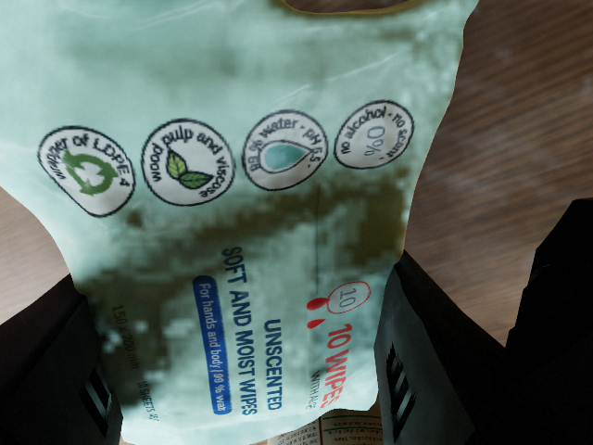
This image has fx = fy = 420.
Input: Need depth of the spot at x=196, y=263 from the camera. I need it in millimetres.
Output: I'd say 77mm.
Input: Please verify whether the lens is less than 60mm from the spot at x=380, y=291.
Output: No.
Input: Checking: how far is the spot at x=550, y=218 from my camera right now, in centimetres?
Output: 14.3cm.
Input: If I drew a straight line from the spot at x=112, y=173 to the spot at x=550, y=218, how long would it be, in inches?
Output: Roughly 5.5in.
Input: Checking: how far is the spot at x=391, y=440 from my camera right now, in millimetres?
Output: Maybe 95mm.
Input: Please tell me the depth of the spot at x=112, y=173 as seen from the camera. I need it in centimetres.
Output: About 6.1cm from the camera.
